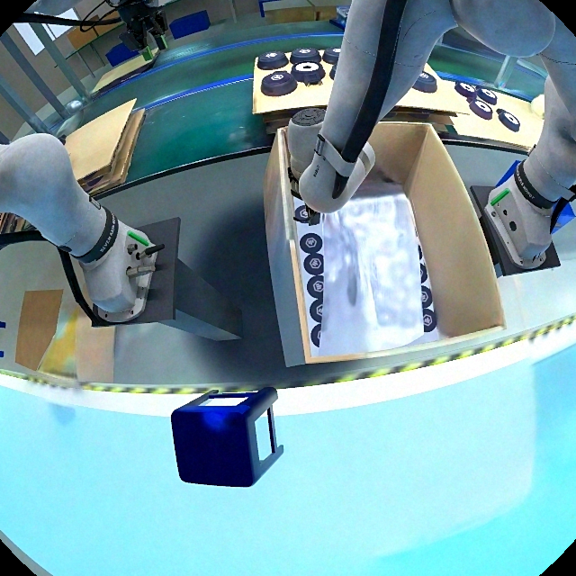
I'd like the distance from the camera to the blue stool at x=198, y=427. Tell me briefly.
It's roughly 704 mm from the lens.
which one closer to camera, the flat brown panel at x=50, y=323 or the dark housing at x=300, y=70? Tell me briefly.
The dark housing is closest.
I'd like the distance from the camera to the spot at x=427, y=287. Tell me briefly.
650 mm or so.
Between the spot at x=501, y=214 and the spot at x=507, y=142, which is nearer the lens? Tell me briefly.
It's the spot at x=501, y=214.
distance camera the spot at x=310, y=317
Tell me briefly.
Approximately 664 mm.
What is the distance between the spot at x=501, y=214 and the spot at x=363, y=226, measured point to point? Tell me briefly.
approx 380 mm
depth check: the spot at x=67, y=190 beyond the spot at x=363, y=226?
No.
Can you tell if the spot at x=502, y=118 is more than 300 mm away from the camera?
Yes.
